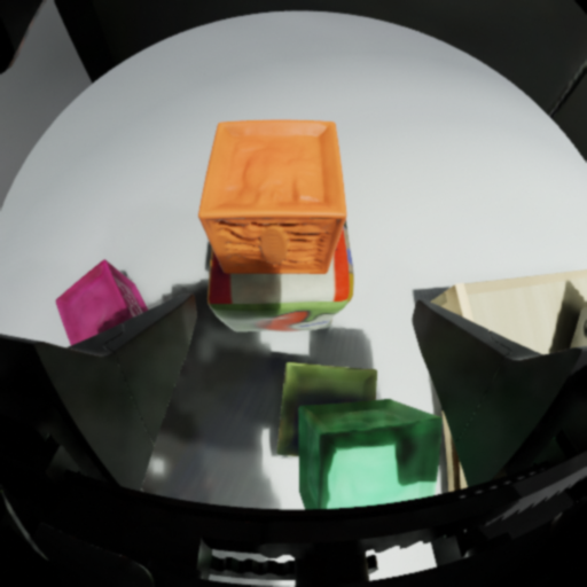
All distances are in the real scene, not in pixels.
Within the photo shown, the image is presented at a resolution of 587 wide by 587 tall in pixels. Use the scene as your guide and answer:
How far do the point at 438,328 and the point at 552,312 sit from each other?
0.606ft

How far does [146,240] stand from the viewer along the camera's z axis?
24.8cm

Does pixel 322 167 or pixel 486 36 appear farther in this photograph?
pixel 486 36

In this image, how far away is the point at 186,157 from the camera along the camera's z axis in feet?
0.922

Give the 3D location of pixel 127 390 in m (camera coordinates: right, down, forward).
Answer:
(-0.042, 0.025, 0.065)

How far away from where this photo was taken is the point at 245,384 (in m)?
0.211

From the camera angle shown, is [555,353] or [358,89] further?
[358,89]

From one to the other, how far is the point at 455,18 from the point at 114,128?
0.820 m

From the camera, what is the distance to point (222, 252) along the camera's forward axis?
130 millimetres

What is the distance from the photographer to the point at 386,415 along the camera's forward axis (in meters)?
0.129

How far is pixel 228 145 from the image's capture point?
11.5cm

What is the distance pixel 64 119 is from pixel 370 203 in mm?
483

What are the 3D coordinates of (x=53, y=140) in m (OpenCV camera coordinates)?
(-0.362, -0.231, 0.303)

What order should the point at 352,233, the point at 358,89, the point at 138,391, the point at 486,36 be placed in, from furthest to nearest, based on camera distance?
the point at 486,36
the point at 358,89
the point at 352,233
the point at 138,391

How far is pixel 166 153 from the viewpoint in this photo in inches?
11.17

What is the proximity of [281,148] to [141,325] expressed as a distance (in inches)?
3.52

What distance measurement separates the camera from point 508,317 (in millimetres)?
178

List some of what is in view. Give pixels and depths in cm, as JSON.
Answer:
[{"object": "orange block", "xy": [291, 222], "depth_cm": 10.7}]
